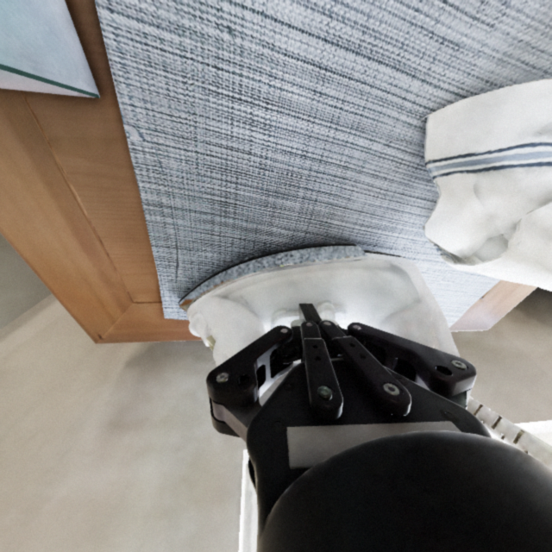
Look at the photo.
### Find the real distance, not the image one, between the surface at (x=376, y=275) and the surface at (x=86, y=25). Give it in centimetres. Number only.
25.0

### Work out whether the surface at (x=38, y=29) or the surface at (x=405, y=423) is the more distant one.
surface at (x=38, y=29)

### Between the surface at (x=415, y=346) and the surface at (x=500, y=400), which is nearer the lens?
surface at (x=415, y=346)

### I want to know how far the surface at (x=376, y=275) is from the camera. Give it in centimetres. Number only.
15.8

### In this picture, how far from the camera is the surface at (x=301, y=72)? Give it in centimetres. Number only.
11.8

